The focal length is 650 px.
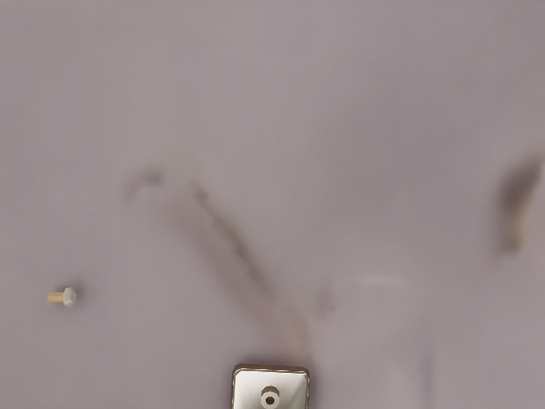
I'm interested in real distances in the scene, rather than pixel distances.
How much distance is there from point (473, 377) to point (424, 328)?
1.6 cm

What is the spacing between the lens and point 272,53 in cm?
13.5

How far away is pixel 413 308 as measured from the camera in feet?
0.469

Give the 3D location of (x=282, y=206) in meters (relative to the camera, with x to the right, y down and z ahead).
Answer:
(0.002, 0.001, 0.140)

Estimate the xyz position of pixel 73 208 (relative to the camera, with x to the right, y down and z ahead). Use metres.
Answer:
(-0.043, 0.001, 0.141)

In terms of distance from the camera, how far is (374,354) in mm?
145

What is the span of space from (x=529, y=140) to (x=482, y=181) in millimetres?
13

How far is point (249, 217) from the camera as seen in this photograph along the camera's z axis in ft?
0.461

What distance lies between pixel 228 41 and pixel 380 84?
33 mm

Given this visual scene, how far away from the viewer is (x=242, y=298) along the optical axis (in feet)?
0.470

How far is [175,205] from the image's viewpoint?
0.460 feet

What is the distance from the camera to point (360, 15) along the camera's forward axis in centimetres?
13.4

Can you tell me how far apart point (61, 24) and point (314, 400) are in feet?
0.323

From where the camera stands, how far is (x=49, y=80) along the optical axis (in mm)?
137

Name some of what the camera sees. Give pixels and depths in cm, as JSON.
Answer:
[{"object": "single screw", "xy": [61, 297], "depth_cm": 14.0}]
